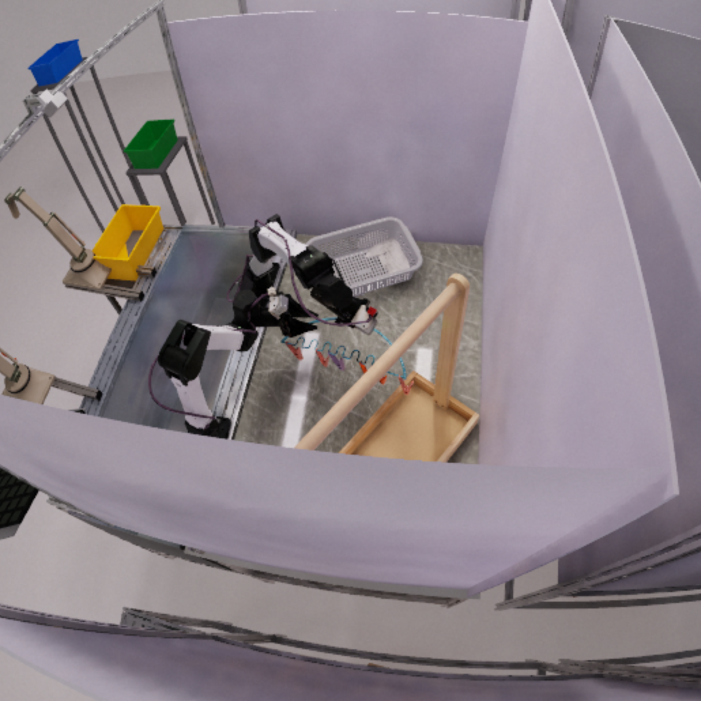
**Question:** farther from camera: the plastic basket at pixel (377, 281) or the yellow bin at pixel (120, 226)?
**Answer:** The yellow bin

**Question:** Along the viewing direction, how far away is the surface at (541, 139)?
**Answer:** 0.89 m

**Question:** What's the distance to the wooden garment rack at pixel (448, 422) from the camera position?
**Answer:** 1.42 m

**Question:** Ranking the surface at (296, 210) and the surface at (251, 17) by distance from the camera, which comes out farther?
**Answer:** The surface at (296, 210)

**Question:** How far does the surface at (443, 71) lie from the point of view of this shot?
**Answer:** 1.24 m

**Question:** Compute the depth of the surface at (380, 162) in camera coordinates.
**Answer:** 1.56 m

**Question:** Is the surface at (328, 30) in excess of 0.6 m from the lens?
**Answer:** Yes

